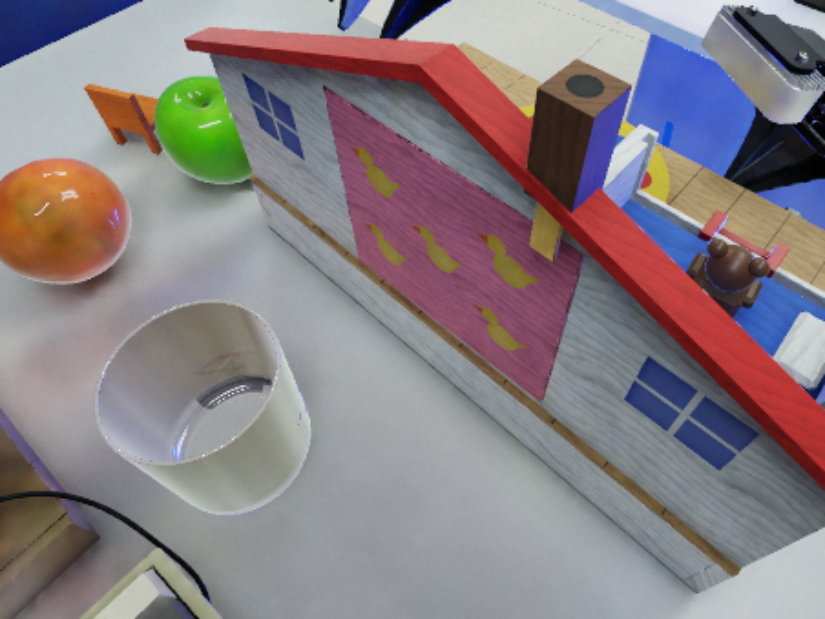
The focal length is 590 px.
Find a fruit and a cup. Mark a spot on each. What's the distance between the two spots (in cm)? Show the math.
Fruit: at (88, 212), depth ≈ 35.5 cm
Cup: at (207, 426), depth ≈ 32.9 cm
Gap across the image ≈ 14.6 cm
Depth gap = 35.5 - 32.9 = 2.6 cm
Total distance = √(gap across the image² + depth gap²) = √(14.6² + 2.6²) = 14.8 cm
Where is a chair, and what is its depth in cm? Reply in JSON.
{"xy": [134, 114], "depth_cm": 44.3}
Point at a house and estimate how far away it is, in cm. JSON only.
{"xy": [595, 364], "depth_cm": 22.7}
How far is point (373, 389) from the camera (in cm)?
35.0
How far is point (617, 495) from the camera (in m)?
0.278
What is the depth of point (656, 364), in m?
0.200
